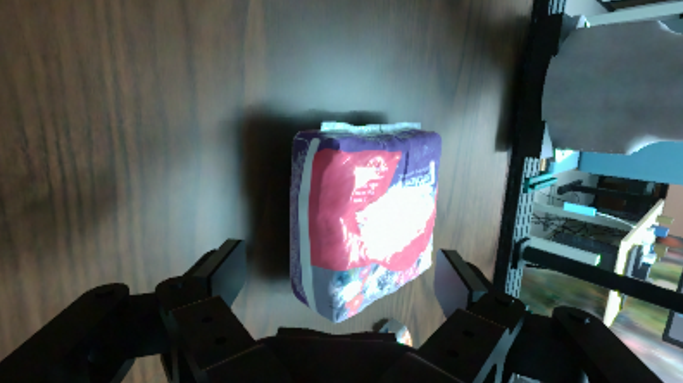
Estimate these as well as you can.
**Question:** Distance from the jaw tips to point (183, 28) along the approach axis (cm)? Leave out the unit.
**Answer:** 4

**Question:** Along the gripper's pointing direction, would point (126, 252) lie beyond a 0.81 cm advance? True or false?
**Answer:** True.

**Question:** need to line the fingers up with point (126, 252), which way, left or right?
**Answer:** left

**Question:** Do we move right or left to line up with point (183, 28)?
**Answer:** left

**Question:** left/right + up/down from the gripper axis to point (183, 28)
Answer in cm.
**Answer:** 8 left / 11 up

